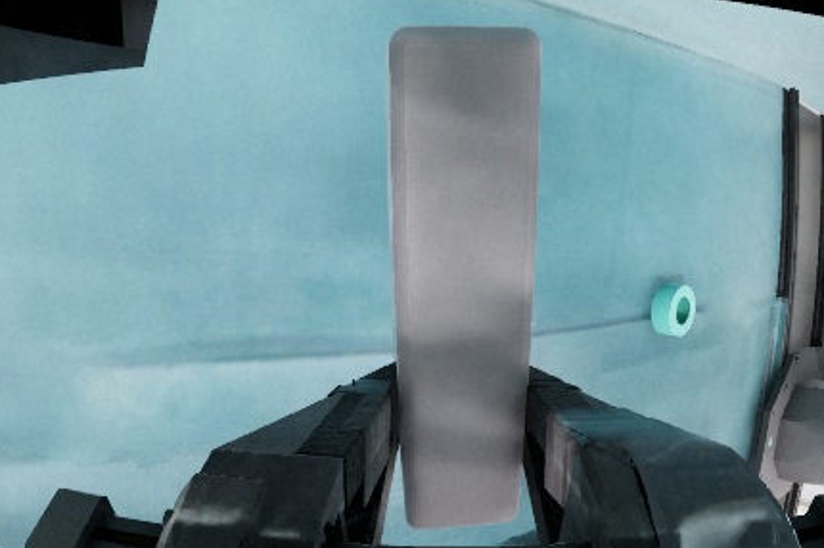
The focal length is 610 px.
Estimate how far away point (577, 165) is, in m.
0.418
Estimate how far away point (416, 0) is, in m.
0.328
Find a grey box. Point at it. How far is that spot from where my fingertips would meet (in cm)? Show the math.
Where the fingertips would meet: pixel (458, 376), depth ≈ 16.8 cm
Grey box: pixel (458, 131), depth ≈ 12.3 cm
Forward = object depth - fingertip depth = 12.3 - 16.8 = -4.5 cm
Right of the fingertips ≈ -0.1 cm
Down from the fingertips ≈ -6.0 cm
Straight-line distance = √(forward² + right² + down²) = √((-4.5)² + (-0.1)² + (-6.0)²) = 7.5 cm
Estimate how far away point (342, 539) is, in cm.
9.7
